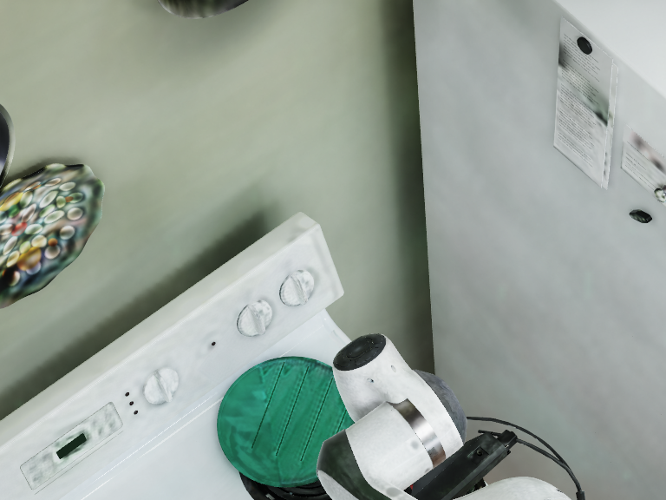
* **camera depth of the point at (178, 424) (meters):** 3.20
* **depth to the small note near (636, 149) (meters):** 2.67
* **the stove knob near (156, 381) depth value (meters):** 3.01
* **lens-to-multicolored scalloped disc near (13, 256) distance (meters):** 2.87
